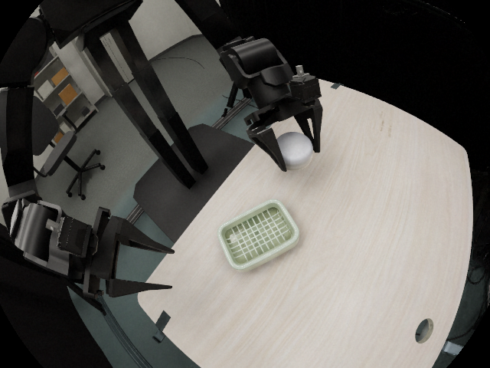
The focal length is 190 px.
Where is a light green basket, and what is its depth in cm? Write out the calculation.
Position in the image: (285, 248)
Edge pixels: (224, 253), (292, 217)
Apparent size = √((292 - 224)² + (253 - 217)²) = 77 px
True size ≈ 12.1 cm
Depth = focal length × true size / apparent size = 190 × 12.1 / 77 = 29.9 cm
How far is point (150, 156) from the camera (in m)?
1.43
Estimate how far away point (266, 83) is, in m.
0.23
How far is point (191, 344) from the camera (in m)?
0.23
